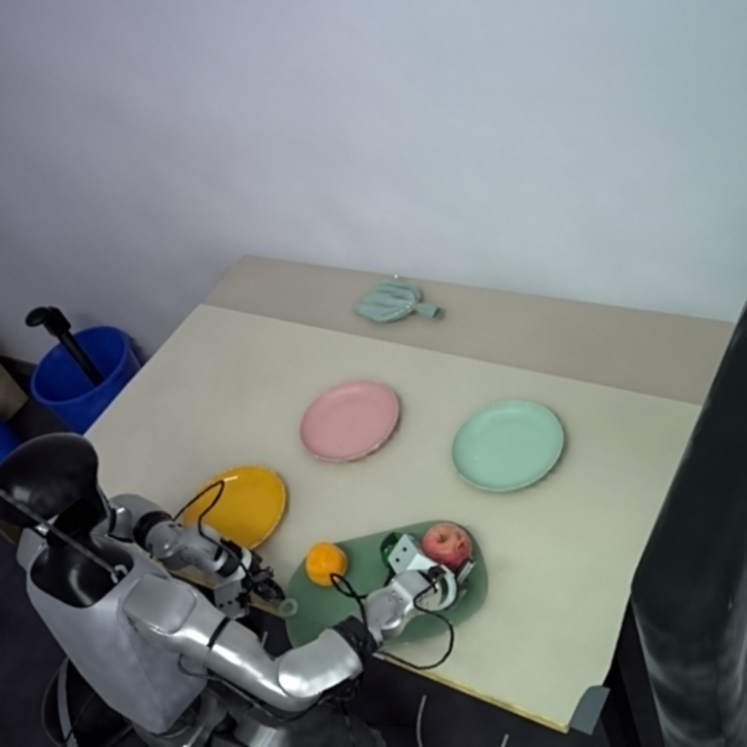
### For a two-finger grasp, how wide is the light green plate at 505,446?
0.6 feet

### Find the depth of the orange fruit.
4.9 feet

### If I'm looking through this camera, how far away is the tied bag at 392,302?
6.3 feet

### Determine whether the pink plate at 338,426 is wider than 0.32 feet.
Yes

### What's the camera depth reading for the light green plate at 505,446?
5.3 feet

